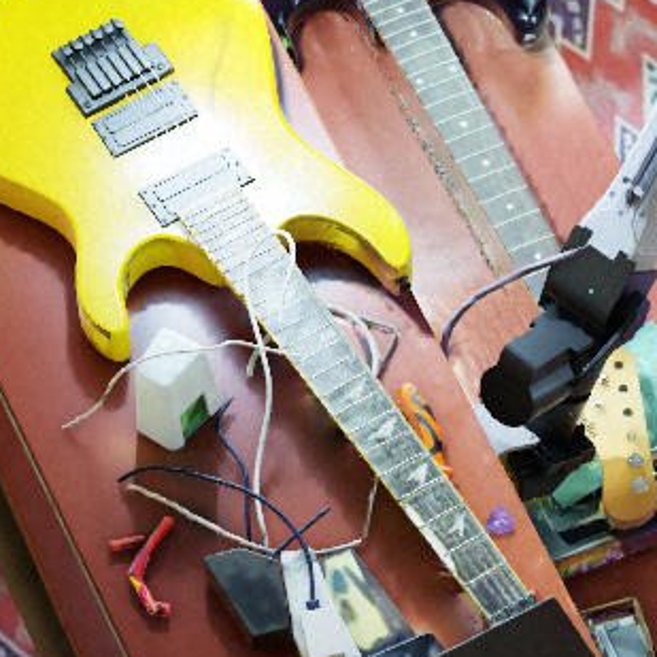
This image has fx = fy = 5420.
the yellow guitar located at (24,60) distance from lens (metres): 4.7
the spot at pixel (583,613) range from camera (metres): 4.7
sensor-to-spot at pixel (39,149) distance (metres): 4.6
